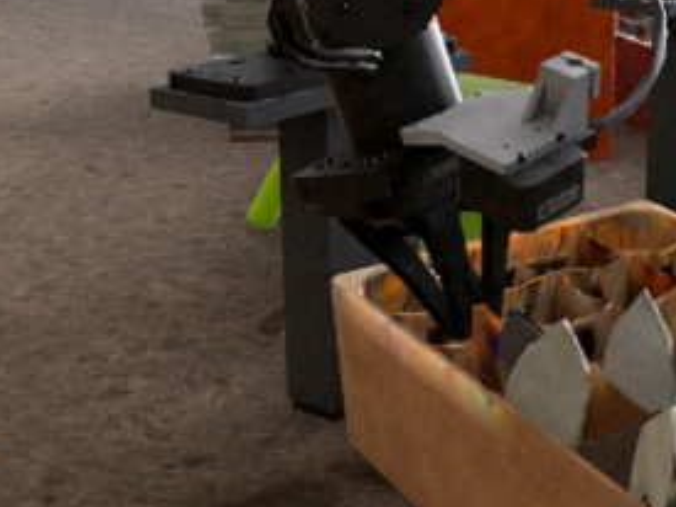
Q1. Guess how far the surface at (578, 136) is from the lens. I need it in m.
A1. 0.534

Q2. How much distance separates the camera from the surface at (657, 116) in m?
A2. 1.185

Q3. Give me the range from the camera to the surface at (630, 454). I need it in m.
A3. 0.599

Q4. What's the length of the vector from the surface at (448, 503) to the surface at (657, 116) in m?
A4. 0.609

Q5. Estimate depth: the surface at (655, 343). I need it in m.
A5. 0.579

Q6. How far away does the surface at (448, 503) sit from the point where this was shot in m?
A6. 0.695

